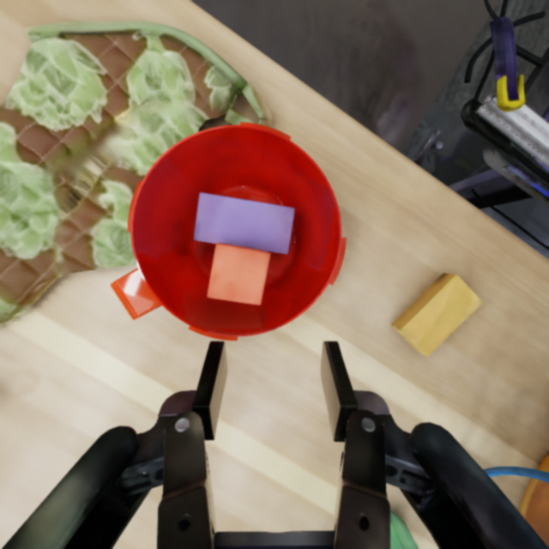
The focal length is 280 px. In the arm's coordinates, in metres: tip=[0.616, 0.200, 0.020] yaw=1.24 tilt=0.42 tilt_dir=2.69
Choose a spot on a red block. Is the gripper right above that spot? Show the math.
Red block: pixel (231, 281)
Going straight down, the gripper lands at: (269, 319)
Gap right in the image ≈ -0.025 m
Gap up in the image ≈ 0.030 m
Image right, in the arm's axes = (cos(yaw), sin(yaw)) = (cos(1.24), sin(1.24)) = (0.325, 0.946)
Image up, in the arm's axes = (-sin(yaw), cos(yaw)) = (-0.946, 0.325)
Move = gap right × image right + gap up × image up = -0.025 × (0.325, 0.946) + 0.030 × (-0.946, 0.325) = (-0.037, -0.014) m
Target = tip + move = (0.616, 0.200) + (-0.037, -0.014) = (0.579, 0.186) m
Length of the move = √((-0.037)² + (-0.014)²) = 0.040 m
Lined up (within 0.02 m)? 0.040 ≥ 0.02, so no
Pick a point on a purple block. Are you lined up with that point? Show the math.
Purple block: pixel (234, 214)
Going straight down, the gripper lands at: (269, 319)
Gap right in the image ≈ -0.026 m
Gap up in the image ≈ 0.079 m
Image right, in the arm's axes = (cos(yaw), sin(yaw)) = (cos(1.24), sin(1.24)) = (0.325, 0.946)
Image up, in the arm's axes = (-sin(yaw), cos(yaw)) = (-0.946, 0.325)
Move = gap right × image right + gap up × image up = -0.026 × (0.325, 0.946) + 0.079 × (-0.946, 0.325) = (-0.083, 0.001) m
Target = tip + move = (0.616, 0.200) + (-0.083, 0.001) = (0.533, 0.201) m
Length of the move = √((-0.083)² + 0.001²) = 0.083 m
Lined up (within 0.02 m)? 0.083 ≥ 0.02, so no
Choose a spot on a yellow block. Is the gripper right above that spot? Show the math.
Yellow block: pixel (415, 326)
Going straight down, the gripper lands at: (269, 319)
Gap right in the image ≈ 0.135 m
Gap up in the image ≈ -0.018 m
Image right, in the arm's axes = (cos(yaw), sin(yaw)) = (cos(1.24), sin(1.24)) = (0.325, 0.946)
Image up, in the arm's axes = (-sin(yaw), cos(yaw)) = (-0.946, 0.325)
Move = gap right × image right + gap up × image up = 0.135 × (0.325, 0.946) + (-0.018) × (-0.946, 0.325) = (0.061, 0.122) m
Target = tip + move = (0.616, 0.200) + (0.061, 0.122) = (0.677, 0.322) m
Length of the move = √(0.061² + 0.122²) = 0.136 m
Lined up (within 0.02 m)? 0.136 ≥ 0.02, so no
